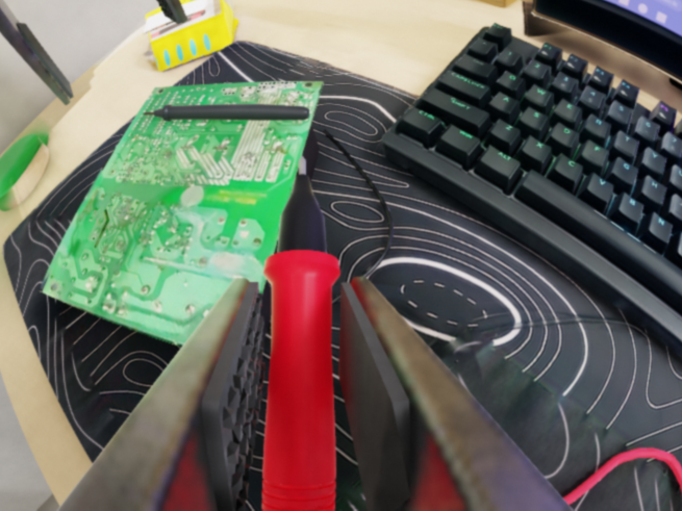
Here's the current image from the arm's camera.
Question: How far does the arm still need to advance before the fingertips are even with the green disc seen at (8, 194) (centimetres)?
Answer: Along the gripper's pointing direction, the green disc seen at (8, 194) lies ahead of the fingertips by 20.4 cm.

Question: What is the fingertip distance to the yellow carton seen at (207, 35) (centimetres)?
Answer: From the fingertips, the distance to the yellow carton seen at (207, 35) comes to 30.7 cm.

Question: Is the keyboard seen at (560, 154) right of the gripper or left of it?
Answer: Relative to the end effector, the keyboard seen at (560, 154) falls on the right.

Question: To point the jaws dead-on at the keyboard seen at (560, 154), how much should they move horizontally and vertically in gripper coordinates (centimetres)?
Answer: The sideways and vertical offset from the gripper's axis to the keyboard seen at (560, 154) is 13.2 cm to the right and 5.0 cm up.

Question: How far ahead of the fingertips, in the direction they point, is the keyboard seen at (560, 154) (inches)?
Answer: The approach depth from the fingertips to the keyboard seen at (560, 154) is about 2.9 in.

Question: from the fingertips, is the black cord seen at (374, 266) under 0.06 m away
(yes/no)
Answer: No.

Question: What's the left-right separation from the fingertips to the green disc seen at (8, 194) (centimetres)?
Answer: Compared with the fingertips, the green disc seen at (8, 194) sits off to the side by 27.3 cm to the left.

